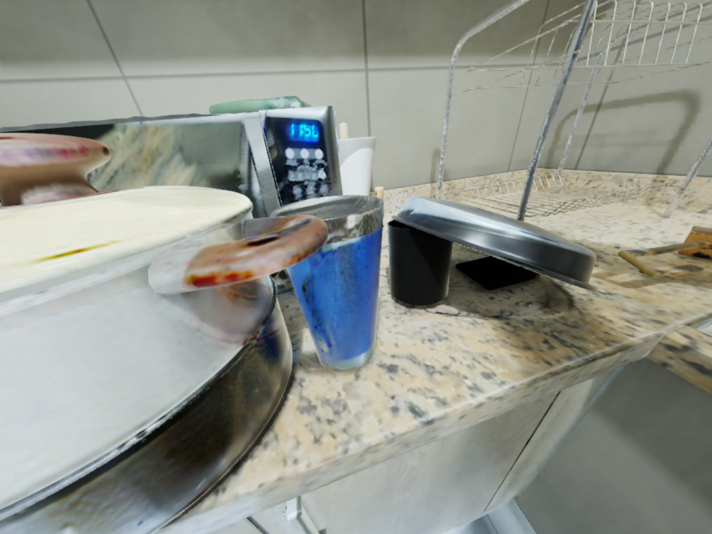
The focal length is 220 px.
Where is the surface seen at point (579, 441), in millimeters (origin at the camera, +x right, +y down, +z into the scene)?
(436, 340, 422)

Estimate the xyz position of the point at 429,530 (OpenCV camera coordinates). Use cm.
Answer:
(18.2, 65.8, 53.5)

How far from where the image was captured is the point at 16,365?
76mm

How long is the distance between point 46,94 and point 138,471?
2.644ft

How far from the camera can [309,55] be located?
0.547 m

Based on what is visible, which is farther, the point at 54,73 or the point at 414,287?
the point at 54,73

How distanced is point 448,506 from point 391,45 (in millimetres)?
1143

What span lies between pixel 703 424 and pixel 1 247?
25.28 inches

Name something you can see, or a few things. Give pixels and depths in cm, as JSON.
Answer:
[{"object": "silver round pan", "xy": [576, 265], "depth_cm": 21.1}, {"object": "metal dish rack", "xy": [578, 39], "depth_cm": 29.4}, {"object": "large round cookware", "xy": [75, 217], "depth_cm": 10.4}]

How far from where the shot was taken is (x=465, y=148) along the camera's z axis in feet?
2.527

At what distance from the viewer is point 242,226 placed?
15.3 cm

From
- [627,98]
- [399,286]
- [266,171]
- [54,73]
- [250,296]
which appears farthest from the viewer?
[627,98]

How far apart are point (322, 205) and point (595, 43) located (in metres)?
1.072

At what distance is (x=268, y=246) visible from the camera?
0.099 meters

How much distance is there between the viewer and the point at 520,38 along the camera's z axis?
0.664 meters

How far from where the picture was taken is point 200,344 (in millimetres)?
125

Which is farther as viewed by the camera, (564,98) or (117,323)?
(564,98)

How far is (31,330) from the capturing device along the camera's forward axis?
7.6 cm
